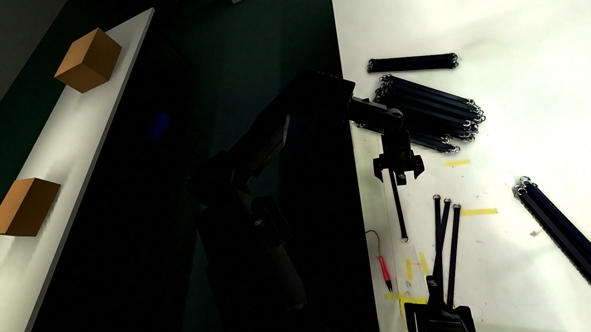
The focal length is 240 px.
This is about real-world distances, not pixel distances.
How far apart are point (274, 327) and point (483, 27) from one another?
1413mm

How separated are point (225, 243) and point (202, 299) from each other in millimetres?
1736

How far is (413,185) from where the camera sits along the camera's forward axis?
2.948 feet

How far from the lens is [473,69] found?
0.992 m

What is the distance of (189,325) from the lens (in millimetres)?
1789

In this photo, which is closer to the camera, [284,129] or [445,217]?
[284,129]

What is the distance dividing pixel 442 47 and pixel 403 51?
164 mm

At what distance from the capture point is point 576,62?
0.859m

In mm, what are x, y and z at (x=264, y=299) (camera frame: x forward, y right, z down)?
(394, -52, 223)

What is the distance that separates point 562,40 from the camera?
0.908 metres

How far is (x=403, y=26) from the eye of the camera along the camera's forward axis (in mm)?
1224

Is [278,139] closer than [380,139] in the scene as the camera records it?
Yes

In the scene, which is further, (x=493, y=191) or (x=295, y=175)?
(x=295, y=175)

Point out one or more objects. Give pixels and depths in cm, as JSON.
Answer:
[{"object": "black strap", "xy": [437, 228], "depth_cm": 81.0}]

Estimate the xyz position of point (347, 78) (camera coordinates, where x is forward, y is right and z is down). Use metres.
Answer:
(1.223, 0.270, -0.454)

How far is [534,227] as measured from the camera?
722 millimetres

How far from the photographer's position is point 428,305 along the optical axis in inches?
22.56

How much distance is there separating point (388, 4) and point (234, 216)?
147.2 centimetres
